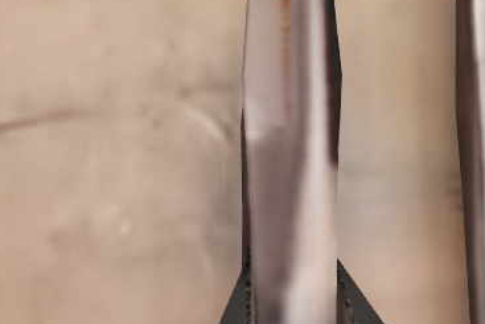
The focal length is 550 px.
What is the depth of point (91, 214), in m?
0.165
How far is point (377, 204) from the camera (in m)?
0.166
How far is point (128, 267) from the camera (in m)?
0.162
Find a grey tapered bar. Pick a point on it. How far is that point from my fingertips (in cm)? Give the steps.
Where the fingertips would meet: at (289, 253), depth ≈ 12.4 cm
Grey tapered bar: at (288, 176), depth ≈ 10.9 cm
Forward = object depth - fingertip depth = 10.9 - 12.4 = -1.5 cm
Right of the fingertips ≈ -0.1 cm
Down from the fingertips ≈ -1.8 cm
Total distance = √(forward² + right² + down²) = √((-1.5)² + (-0.1)² + (-1.8)²) = 2.3 cm
